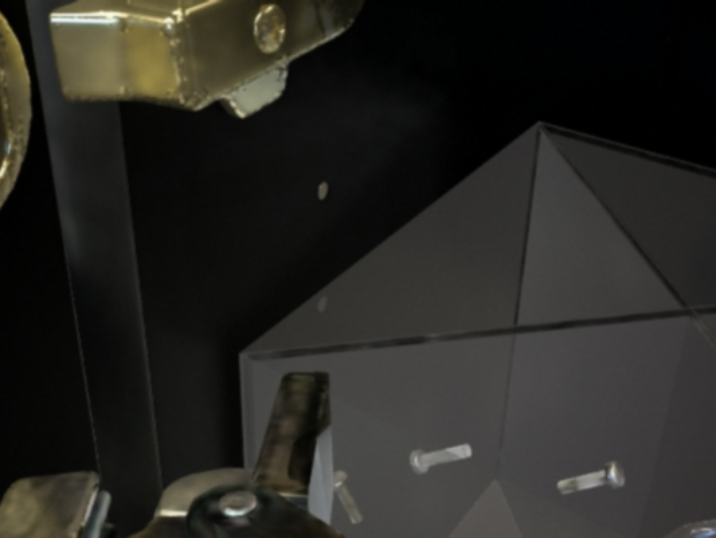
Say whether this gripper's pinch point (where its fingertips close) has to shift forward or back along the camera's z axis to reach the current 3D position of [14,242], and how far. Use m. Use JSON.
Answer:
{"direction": "back", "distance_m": 0.023}

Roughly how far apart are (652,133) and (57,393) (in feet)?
1.867

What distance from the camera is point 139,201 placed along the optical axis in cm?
17.4

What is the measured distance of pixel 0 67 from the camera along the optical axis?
132 millimetres

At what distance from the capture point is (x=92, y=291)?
18.7cm

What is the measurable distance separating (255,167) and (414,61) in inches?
3.10

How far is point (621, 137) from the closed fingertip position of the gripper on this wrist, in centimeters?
42.5

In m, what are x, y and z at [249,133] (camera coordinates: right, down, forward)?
(-0.022, -0.027, 0.202)

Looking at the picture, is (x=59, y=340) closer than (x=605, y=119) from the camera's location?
Yes

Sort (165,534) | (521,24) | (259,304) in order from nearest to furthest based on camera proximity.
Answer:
(165,534) < (259,304) < (521,24)

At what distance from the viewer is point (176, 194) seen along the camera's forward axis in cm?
18.4

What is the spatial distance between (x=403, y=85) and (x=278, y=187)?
0.064 meters

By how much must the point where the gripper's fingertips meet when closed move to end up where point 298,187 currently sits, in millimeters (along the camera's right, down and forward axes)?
(-53, -39, 58)

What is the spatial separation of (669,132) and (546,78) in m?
0.333

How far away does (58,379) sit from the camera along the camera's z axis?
164 millimetres

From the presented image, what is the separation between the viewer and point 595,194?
10.99 inches

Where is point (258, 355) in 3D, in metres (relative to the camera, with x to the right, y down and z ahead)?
(-0.021, 0.019, 0.215)

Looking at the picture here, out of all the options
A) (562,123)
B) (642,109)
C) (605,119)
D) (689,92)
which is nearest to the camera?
(562,123)

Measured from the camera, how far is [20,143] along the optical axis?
138 mm

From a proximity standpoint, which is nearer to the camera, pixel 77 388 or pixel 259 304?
pixel 77 388

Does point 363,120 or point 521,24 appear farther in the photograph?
point 521,24

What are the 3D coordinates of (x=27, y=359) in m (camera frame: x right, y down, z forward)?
(-0.051, 0.014, 0.156)

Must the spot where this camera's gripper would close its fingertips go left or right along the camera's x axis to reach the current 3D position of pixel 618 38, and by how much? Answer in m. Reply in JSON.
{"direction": "right", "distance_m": 0.089}

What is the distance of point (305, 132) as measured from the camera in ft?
0.732

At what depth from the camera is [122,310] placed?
7.30 inches

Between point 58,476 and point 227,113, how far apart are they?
9.7cm
